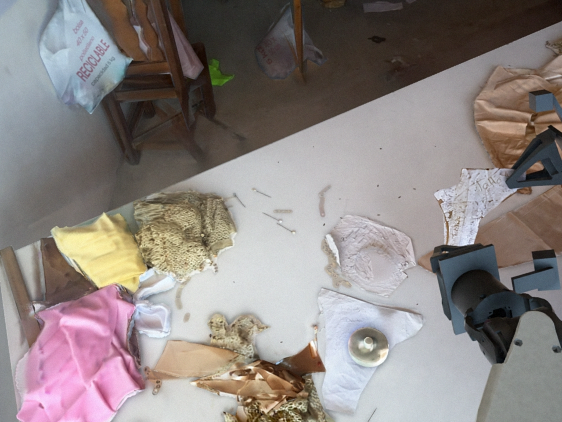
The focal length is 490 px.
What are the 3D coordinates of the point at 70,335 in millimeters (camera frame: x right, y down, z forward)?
(-371, 219, 868)

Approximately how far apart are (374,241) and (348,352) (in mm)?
253

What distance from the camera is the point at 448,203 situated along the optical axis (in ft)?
2.684

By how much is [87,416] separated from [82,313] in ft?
0.578

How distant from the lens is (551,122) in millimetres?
1154

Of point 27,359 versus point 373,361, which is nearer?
point 373,361

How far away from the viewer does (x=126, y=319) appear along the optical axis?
3.012 ft

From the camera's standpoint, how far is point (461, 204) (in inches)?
31.99

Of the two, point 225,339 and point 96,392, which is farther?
point 225,339

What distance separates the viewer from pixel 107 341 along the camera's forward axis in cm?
88.6

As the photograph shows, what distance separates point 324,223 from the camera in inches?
41.84

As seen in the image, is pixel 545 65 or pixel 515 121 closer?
pixel 515 121

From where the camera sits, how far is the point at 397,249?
0.994 meters

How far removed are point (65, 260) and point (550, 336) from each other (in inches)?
37.22

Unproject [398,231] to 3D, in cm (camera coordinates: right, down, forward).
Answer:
(24.4, 4.2, 102.4)

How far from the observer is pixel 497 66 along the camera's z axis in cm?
136.9

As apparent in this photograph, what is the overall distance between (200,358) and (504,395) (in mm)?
586
